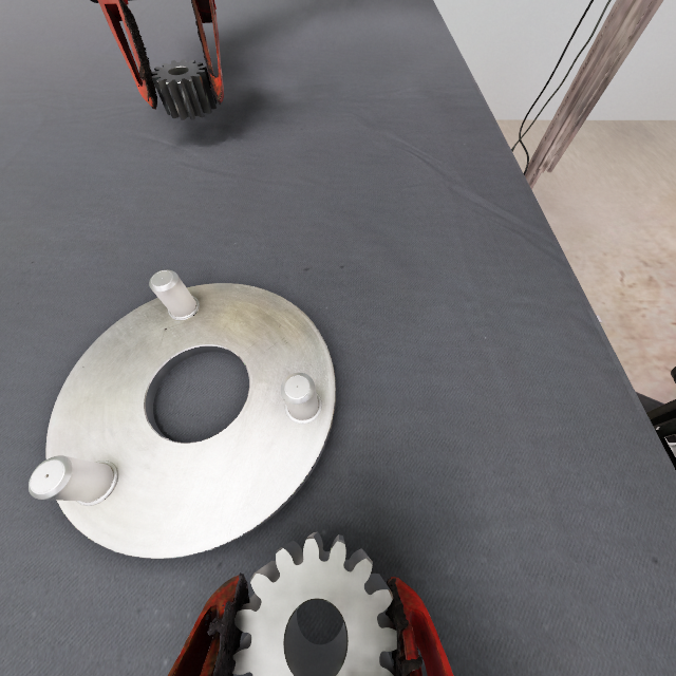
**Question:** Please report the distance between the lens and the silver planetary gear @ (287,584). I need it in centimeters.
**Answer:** 8.0 cm

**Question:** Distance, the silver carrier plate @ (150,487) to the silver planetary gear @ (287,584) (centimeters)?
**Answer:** 8.4 cm

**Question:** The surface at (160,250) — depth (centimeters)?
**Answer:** 21.1 cm

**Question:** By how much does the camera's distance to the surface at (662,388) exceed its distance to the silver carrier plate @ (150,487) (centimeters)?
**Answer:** 97.4 cm

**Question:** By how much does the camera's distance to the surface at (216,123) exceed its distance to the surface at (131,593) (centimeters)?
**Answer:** 17.7 cm

